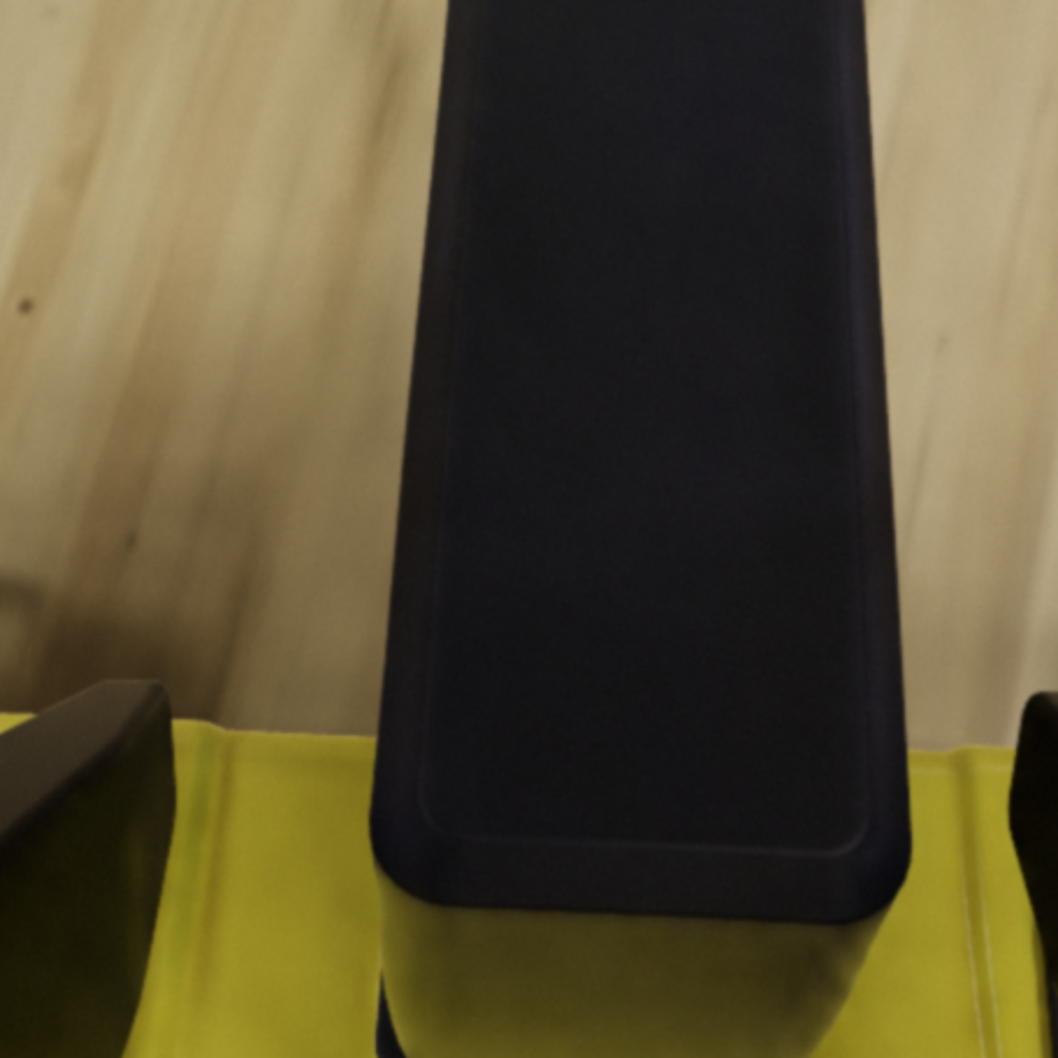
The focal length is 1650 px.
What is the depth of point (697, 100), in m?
0.111
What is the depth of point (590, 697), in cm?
9.1
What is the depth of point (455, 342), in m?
0.102
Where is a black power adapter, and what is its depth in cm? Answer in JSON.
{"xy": [704, 397], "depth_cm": 10.0}
